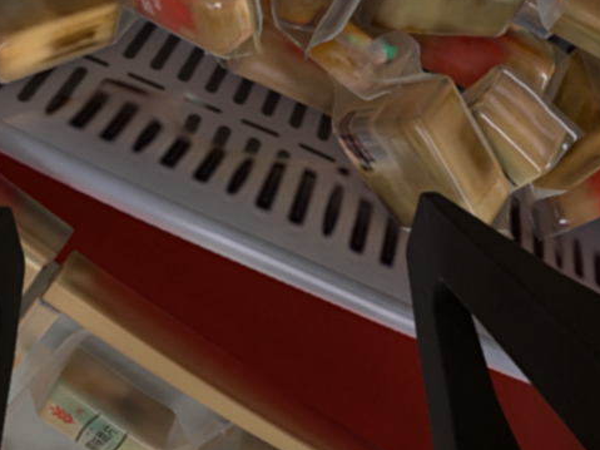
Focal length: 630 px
[INFO] the spot at pixel x=163, y=223 range from camera: 0.258 metres
[INFO] the spot at pixel x=252, y=94 range from camera: 0.305 metres
[INFO] the spot at pixel x=452, y=217 range from camera: 0.089 metres
[INFO] the spot at pixel x=8, y=226 range from camera: 0.093 metres
